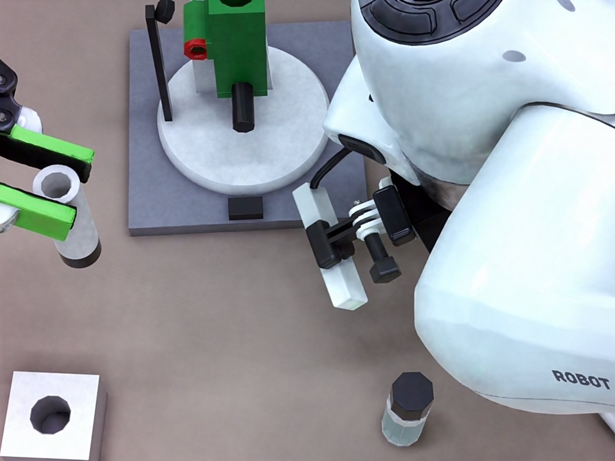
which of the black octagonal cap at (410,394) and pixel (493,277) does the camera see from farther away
the black octagonal cap at (410,394)

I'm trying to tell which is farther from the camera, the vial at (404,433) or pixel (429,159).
the vial at (404,433)

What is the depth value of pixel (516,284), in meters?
about 0.428 m

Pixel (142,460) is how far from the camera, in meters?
about 0.725 m

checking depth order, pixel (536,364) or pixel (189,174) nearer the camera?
pixel (536,364)

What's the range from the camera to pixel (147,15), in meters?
about 0.697 m

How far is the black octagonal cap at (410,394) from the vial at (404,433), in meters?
about 0.048 m

